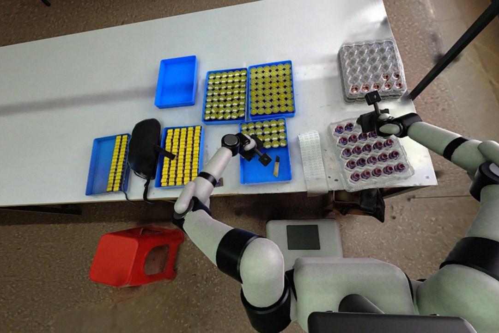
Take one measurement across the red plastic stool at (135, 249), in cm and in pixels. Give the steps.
Real size ≈ 39.6 cm
Edge pixels: (133, 228), (140, 285)
Apparent size = √((140 − 133)² + (285 − 228)²) = 57 px
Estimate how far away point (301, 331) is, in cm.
137.3
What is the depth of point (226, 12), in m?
1.314
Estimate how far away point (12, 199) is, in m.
1.149
